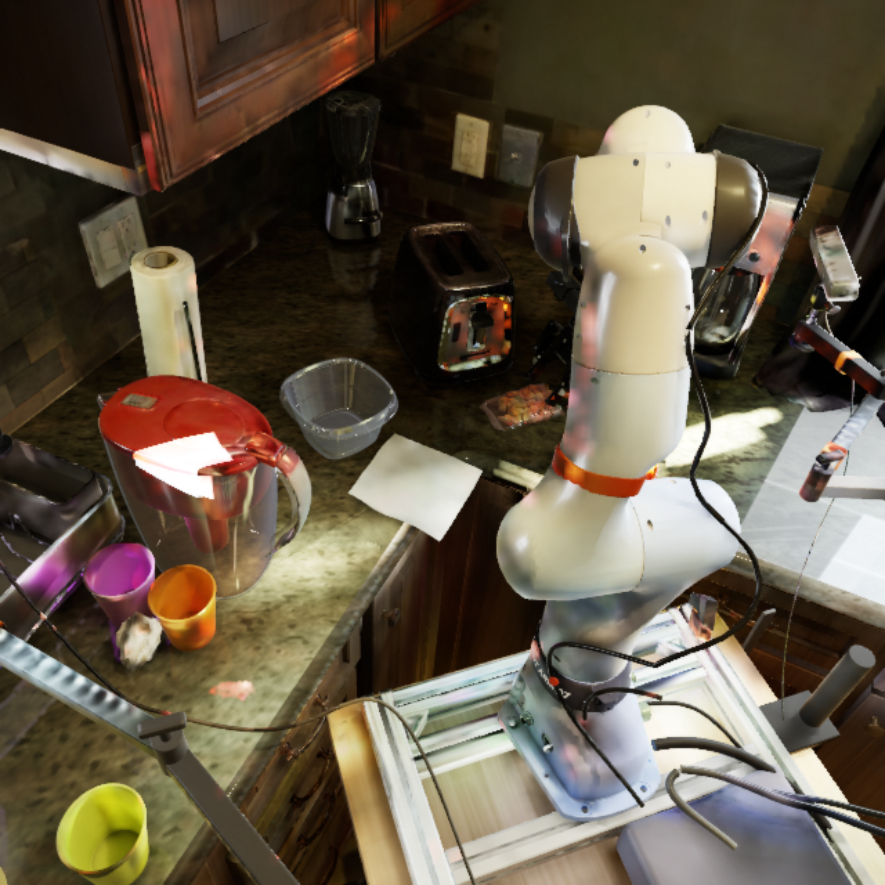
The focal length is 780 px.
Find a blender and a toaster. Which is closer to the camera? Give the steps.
Blender: pixel (350, 223), depth ≈ 162.9 cm
Toaster: pixel (441, 335), depth ≈ 129.6 cm
Depths: 129.6 < 162.9
Closer to the camera: toaster
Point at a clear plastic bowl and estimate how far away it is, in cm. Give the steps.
Location: (346, 379)
Endpoints: (314, 363), (370, 444)
Apparent size = √((370 - 314)² + (444 - 363)²) = 98 px
Physical size ≈ 15.7 cm
Distance from the camera = focal length × physical size / apparent size = 780 × 15.7 / 98 = 125.0 cm
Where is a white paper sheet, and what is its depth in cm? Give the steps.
Location: (437, 488)
Endpoints: (370, 462), (461, 506)
Apparent size = √((461 - 370)² + (506 - 462)²) = 101 px
Physical size ≈ 15.8 cm
Distance from the camera = focal length × physical size / apparent size = 780 × 15.8 / 101 = 122.0 cm
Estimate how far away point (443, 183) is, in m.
1.71
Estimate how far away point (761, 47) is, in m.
1.30
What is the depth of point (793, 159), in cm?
127.8
